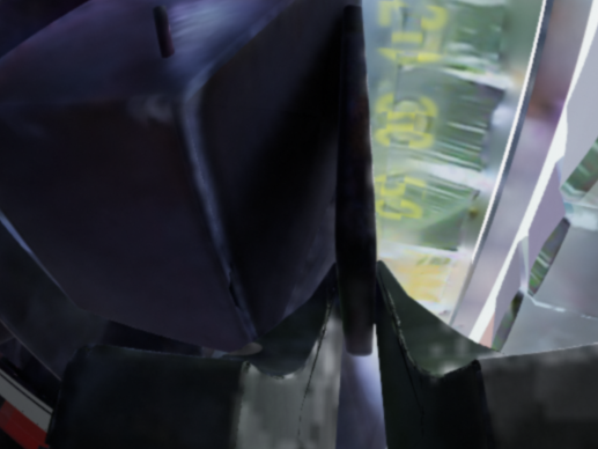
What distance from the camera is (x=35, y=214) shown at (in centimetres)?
14.8

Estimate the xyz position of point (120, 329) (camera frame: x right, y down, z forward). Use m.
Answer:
(-0.140, 0.082, 0.295)

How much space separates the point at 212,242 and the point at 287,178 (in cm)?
5.9

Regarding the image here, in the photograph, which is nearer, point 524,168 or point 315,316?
point 315,316

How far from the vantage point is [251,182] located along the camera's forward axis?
142mm

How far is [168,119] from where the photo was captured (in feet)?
0.304

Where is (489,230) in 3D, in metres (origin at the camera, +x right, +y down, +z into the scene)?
(0.247, 0.011, 0.493)

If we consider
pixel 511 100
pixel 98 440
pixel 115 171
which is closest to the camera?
pixel 98 440

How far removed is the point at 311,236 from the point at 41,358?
191 millimetres

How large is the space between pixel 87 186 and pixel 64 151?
15mm

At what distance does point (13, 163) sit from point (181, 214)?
0.075m

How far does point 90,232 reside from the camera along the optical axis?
0.145 meters

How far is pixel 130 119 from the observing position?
0.318 feet

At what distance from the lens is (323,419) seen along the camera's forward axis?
8.5 centimetres

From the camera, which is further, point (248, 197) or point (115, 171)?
point (248, 197)

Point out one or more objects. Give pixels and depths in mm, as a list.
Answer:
- dark grey smartphone [355,189]: 106 mm

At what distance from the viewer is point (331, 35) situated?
0.614 feet

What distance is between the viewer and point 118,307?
0.642 feet
